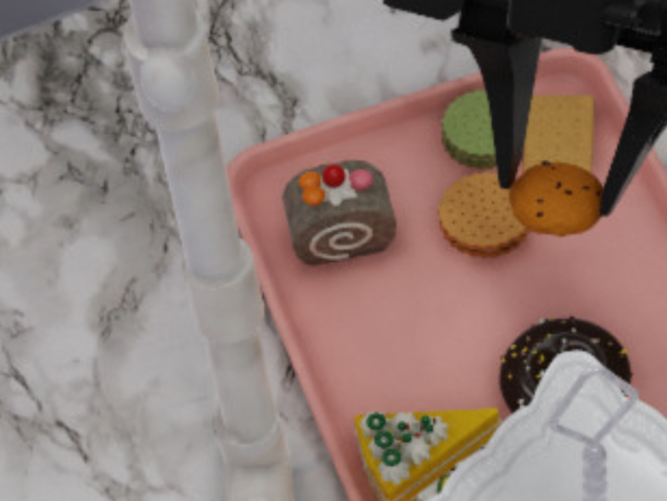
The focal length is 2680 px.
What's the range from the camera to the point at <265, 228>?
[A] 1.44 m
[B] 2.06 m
[A] 1.44 m
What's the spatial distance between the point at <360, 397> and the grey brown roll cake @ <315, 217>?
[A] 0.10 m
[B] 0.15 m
[A] 0.10 m
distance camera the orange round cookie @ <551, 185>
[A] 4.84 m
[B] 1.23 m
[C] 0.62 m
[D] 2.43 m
[B] 1.23 m
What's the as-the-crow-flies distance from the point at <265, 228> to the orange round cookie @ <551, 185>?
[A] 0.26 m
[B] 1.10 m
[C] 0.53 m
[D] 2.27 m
[A] 0.26 m
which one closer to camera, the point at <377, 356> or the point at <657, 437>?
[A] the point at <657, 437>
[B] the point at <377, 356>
[A] the point at <657, 437>
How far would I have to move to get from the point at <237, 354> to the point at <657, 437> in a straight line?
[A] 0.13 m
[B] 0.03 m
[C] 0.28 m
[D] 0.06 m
[C] 0.28 m
